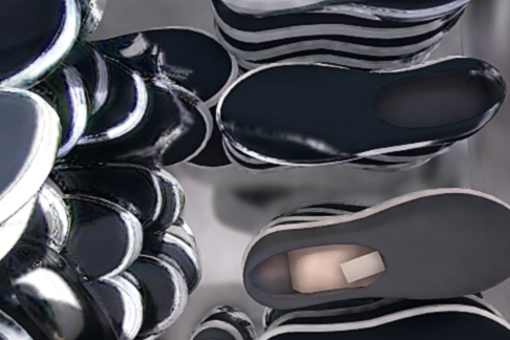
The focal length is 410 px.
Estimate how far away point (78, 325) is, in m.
0.361
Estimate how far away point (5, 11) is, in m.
0.270
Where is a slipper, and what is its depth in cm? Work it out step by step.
Position in the image: (276, 115)
Endpoints: (216, 116), (500, 106)
Size in the image = sqrt((500 - 216)**2 + (116 - 106)**2) = 284 px
True size ~ 23.3 cm
Distance = focal length * true size / size in the image = 410 * 23.3 / 284 = 33.6 cm
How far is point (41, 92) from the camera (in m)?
0.327
